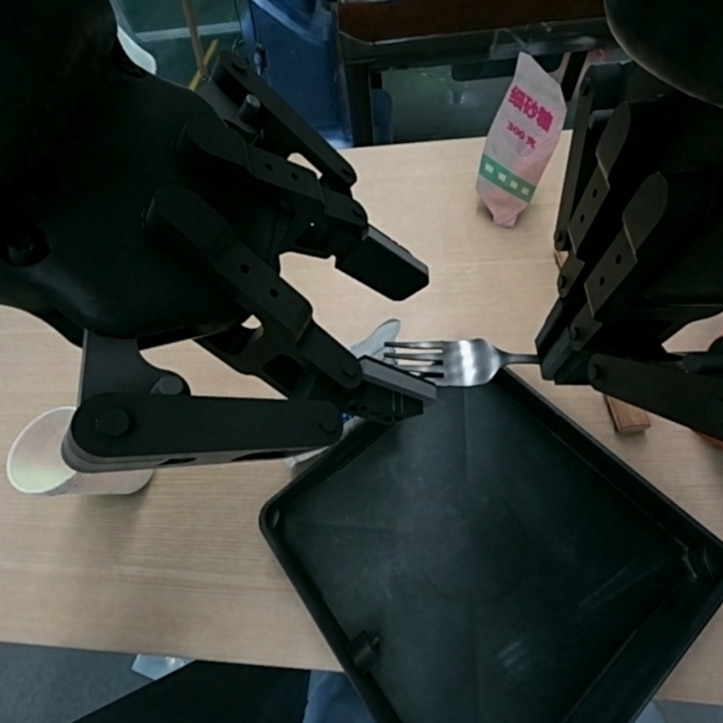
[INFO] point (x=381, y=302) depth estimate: 47 cm
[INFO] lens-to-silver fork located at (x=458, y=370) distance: 18 cm
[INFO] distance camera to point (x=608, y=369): 11 cm
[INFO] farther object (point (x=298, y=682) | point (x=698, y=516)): point (x=298, y=682)
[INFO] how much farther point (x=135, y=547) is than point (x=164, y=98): 27 cm
